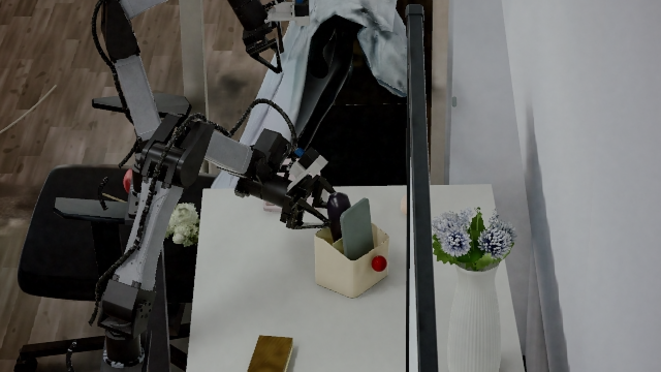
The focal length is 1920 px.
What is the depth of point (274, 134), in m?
3.732
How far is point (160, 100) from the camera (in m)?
4.737
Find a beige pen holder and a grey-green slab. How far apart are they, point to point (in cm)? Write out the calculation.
Beige pen holder: at (354, 284), depth ≈ 366.5 cm
Grey-green slab: at (354, 217), depth ≈ 363.3 cm
Difference in the image plane ≈ 12.8 cm
Depth difference = 366.5 - 363.3 = 3.2 cm
Straight-line distance = √(difference in the image plane² + depth difference²) = √(12.8² + 3.2²) = 13.2 cm
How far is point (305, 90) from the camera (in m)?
4.436
